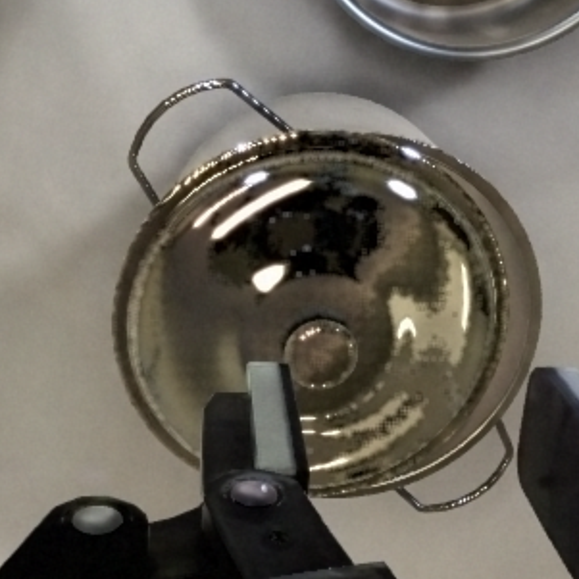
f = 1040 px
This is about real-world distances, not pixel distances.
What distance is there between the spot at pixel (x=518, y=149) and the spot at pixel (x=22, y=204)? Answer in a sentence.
It comes to 147 millimeters.
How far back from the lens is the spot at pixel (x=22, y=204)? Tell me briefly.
302 millimeters from the camera.
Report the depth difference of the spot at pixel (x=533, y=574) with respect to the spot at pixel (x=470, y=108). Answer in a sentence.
It's 62 millimeters farther away.
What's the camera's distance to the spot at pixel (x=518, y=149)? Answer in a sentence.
It's 312 millimeters away.
